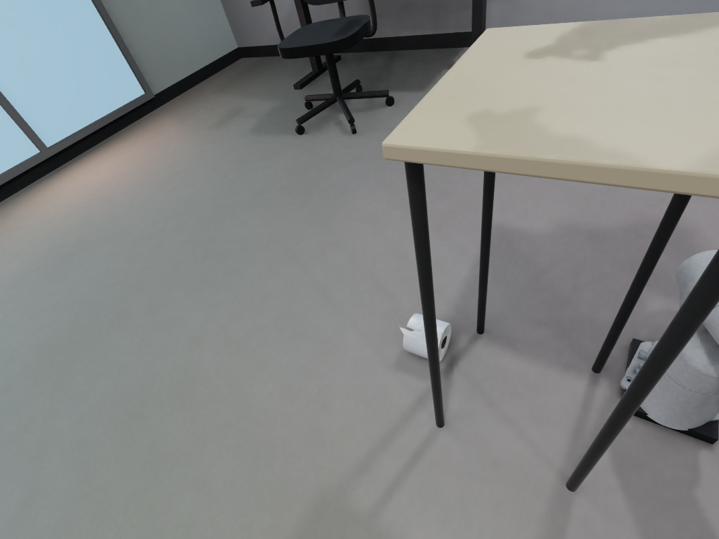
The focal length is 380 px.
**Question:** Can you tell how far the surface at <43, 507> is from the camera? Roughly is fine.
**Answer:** 40 inches

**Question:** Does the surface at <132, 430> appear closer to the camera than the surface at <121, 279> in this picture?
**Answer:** yes

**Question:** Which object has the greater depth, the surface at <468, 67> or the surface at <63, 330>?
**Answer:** the surface at <63, 330>

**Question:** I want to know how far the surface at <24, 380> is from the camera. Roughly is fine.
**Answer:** 53 inches

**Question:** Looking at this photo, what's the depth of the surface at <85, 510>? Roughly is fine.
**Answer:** 39 inches

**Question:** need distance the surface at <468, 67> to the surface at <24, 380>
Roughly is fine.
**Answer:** 70 inches

